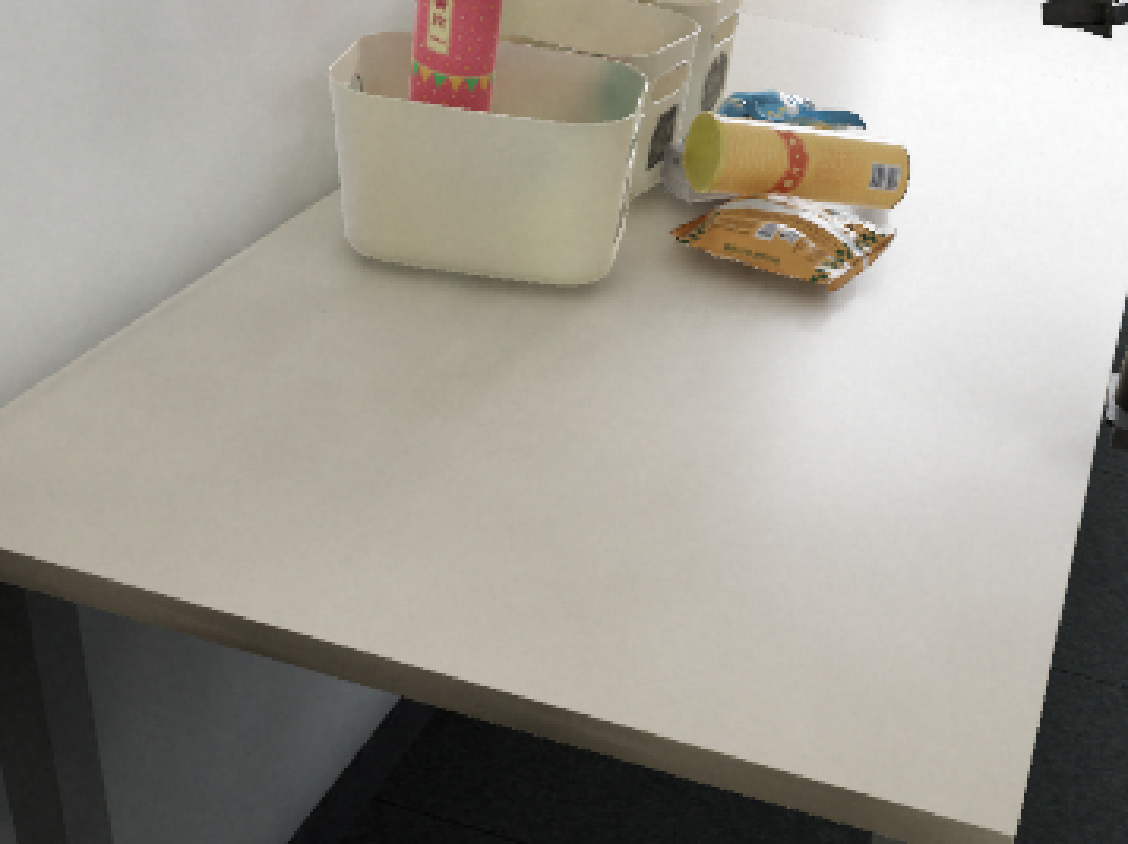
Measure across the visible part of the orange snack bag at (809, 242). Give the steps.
True span ≈ 16.1 cm
Edge pixels: (707, 212), (874, 261)
Apparent span = sqrt((874 - 707)^2 + (261 - 212)^2) = 174 px
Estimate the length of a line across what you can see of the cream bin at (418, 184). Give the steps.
True span ≈ 23.1 cm
Edge pixels: (335, 136), (631, 178)
Apparent span = sqrt((631 - 335)^2 + (178 - 136)^2) = 299 px
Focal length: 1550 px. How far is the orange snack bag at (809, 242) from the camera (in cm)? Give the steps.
Distance from the camera = focal length * true span / apparent span = 1550 * 16.1 / 174 = 143.4 cm
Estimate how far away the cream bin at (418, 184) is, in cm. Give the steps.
Distance from the camera = focal length * true span / apparent span = 1550 * 23.1 / 299 = 119.7 cm
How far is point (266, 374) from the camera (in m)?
1.092
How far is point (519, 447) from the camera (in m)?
1.055
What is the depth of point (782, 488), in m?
1.054
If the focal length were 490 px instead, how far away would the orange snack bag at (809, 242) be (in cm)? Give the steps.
Distance from the camera = focal length * true span / apparent span = 490 * 16.1 / 174 = 45.3 cm
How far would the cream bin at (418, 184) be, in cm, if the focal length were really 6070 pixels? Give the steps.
Distance from the camera = focal length * true span / apparent span = 6070 * 23.1 / 299 = 469.0 cm
